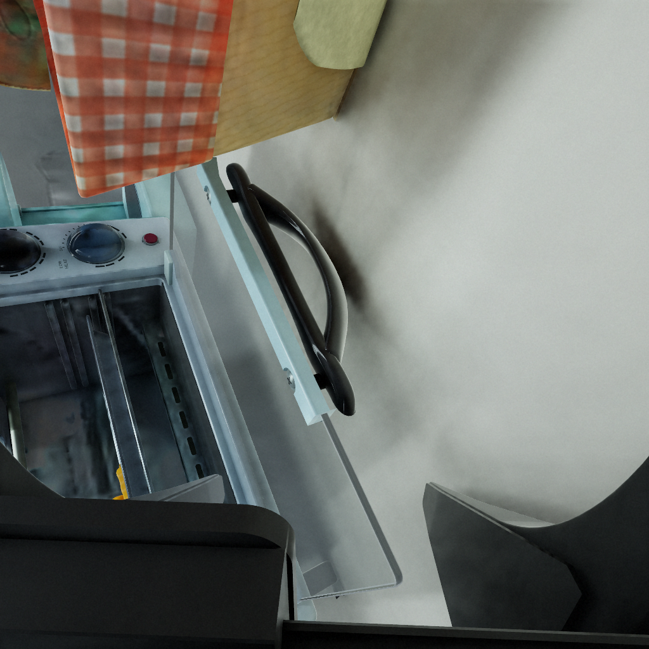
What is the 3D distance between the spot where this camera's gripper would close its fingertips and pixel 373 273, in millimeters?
87

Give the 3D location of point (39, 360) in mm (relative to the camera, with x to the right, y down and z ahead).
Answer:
(-242, 30, 361)

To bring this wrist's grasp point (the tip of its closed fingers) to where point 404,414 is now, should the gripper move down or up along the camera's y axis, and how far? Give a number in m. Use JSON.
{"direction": "up", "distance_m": 0.023}

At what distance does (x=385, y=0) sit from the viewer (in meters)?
0.140

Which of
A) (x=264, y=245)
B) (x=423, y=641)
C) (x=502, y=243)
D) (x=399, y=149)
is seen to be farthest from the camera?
(x=264, y=245)

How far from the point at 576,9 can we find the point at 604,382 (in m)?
0.087

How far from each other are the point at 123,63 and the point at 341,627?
0.128 meters

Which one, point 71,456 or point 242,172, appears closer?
point 242,172

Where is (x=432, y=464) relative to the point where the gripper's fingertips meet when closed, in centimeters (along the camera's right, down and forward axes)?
(4.4, -0.4, 1.3)

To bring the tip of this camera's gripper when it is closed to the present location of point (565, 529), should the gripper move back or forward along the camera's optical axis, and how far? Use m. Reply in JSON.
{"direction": "back", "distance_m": 0.087}

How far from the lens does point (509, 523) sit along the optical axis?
0.092m

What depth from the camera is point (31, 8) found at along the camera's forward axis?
0.553 feet

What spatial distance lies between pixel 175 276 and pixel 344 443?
0.587 feet

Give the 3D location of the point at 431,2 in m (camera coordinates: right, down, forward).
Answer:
(0.032, -0.097, 0.128)

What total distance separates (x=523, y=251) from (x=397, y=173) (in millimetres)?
58

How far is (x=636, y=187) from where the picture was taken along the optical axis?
9.2 cm

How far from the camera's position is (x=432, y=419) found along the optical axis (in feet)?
0.540

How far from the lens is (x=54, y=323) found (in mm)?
325

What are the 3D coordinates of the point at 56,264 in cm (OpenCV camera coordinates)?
(-19.1, -4.3, 30.3)

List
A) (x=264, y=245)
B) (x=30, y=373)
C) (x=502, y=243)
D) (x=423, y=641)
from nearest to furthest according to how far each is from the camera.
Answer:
(x=423, y=641) < (x=502, y=243) < (x=264, y=245) < (x=30, y=373)

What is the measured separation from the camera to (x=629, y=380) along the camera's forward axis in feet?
0.331

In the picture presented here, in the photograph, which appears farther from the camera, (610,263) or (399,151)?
(399,151)

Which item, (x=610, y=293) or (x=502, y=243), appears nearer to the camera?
(x=610, y=293)

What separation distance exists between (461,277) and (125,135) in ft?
0.367

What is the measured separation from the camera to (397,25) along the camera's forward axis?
141 millimetres

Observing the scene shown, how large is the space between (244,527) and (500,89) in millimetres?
124

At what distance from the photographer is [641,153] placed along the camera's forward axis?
0.296 feet
